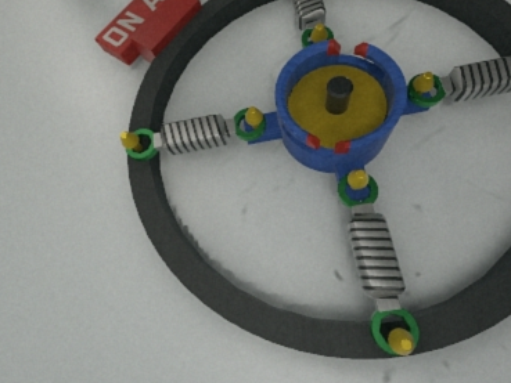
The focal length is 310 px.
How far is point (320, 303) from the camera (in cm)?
14.6
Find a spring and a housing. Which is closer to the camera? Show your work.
Spring: at (373, 227), depth ≈ 13.2 cm
Housing: at (295, 68), depth ≈ 15.5 cm
Comparison: 13.2 < 15.5
Answer: spring
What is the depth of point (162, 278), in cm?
16.0
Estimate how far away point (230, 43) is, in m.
0.205
